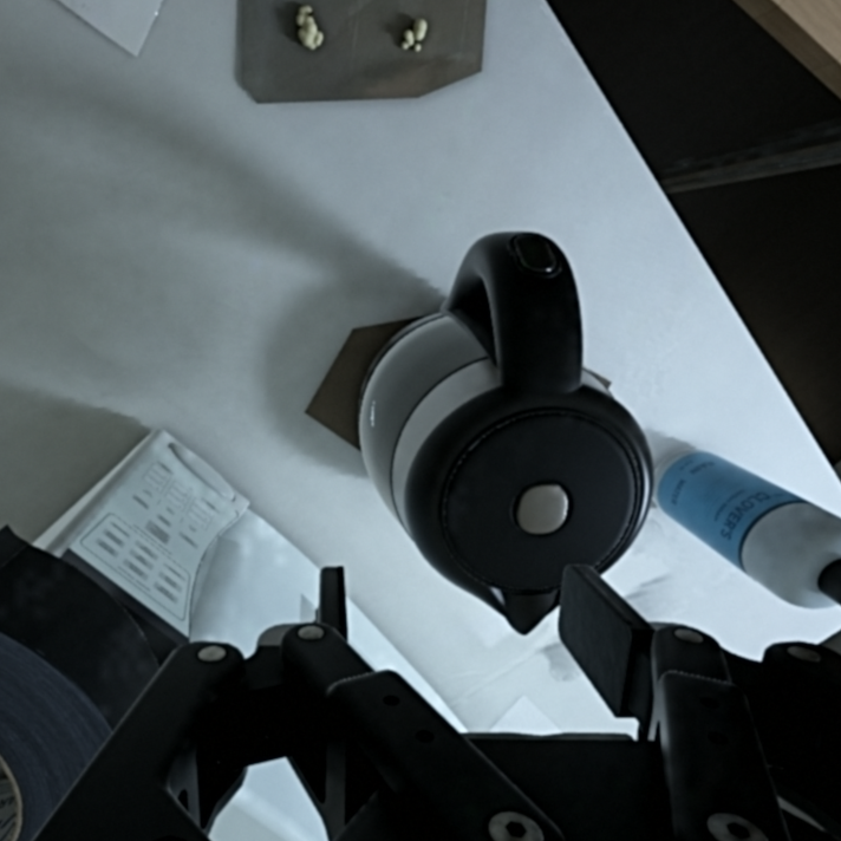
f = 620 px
more distant: the black glass kettle @ (470,395) or the blue white squeeze bottle @ (794,556) = blue white squeeze bottle
width of the black glass kettle @ (470,395) in scene (millimeters) = 133
